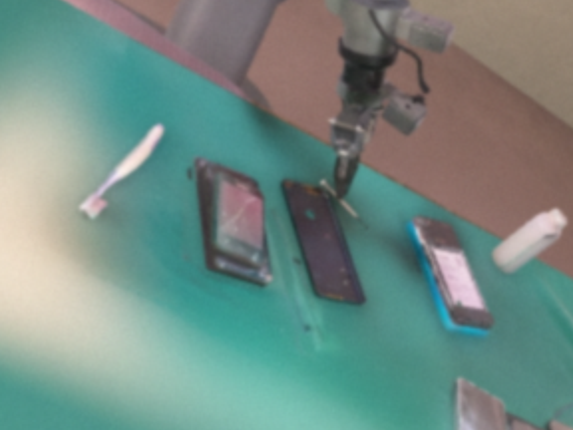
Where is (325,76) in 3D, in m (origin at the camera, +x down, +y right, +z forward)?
(-0.413, 0.119, 3.150)

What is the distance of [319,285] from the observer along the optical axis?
1.168 metres

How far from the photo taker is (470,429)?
3.797 feet

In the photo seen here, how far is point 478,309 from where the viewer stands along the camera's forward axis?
1.302 m

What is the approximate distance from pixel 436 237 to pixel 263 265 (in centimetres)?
32.3

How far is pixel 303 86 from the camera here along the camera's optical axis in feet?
9.962

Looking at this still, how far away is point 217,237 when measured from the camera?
3.521ft

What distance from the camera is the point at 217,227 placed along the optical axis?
3.553 feet

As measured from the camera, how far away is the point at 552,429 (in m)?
1.257

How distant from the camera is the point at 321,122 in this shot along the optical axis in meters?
2.976

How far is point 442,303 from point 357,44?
340 mm

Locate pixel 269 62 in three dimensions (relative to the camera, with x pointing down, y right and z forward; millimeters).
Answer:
(-433, -47, 3003)
